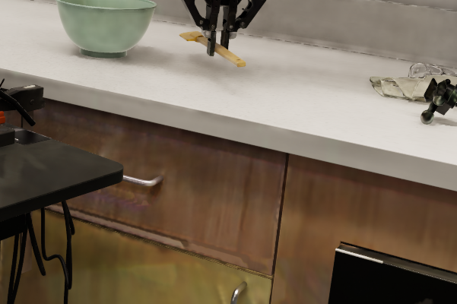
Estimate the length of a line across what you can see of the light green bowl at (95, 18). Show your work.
Real span ≈ 13.8 cm
Edge pixels: (63, 26), (149, 26)
Span in the image = 149 - 63 = 86 px
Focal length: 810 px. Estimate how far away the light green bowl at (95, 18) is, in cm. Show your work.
Distance from the camera = focal length × real span / span in the image = 810 × 13.8 / 86 = 130.0 cm
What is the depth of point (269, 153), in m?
1.022
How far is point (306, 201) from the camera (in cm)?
100.8
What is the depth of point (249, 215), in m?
1.054
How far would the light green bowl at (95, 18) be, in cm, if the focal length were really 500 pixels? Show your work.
Distance from the camera = focal length × real span / span in the image = 500 × 13.8 / 86 = 80.2 cm
